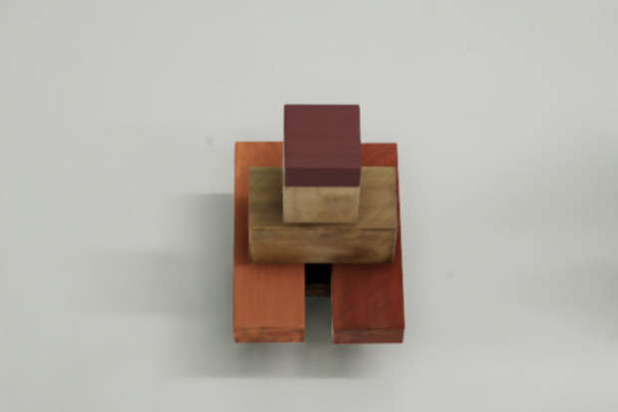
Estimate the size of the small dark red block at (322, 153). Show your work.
Actual size ≈ 3.2 cm
Opposite edges: (322, 104), (322, 186)
Size in pixels = 186 − 104 = 82 px
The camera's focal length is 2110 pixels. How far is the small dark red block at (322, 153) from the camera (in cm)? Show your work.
Distance = focal length × actual size ÷ size in pixels = 2110 × 3.2 ÷ 82 = 82.3 cm
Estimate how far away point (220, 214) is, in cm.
92.5
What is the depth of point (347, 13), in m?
0.981
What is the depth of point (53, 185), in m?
0.929
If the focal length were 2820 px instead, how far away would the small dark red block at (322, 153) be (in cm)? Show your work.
Distance = focal length × actual size ÷ size in pixels = 2820 × 3.2 ÷ 82 = 110.0 cm
